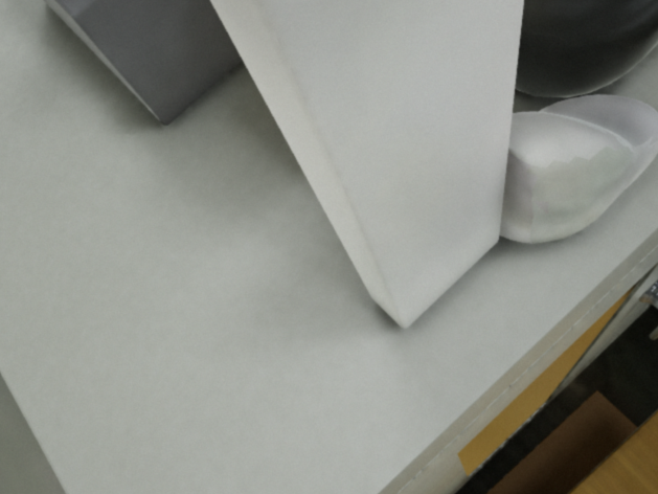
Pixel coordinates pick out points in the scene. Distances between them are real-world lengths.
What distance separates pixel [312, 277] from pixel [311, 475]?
8.4 cm

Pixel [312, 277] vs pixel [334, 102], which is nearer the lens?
pixel [334, 102]

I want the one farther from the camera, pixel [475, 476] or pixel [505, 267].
pixel [475, 476]

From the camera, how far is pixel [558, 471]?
116.7 cm

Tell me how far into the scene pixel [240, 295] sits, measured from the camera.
27.9 cm

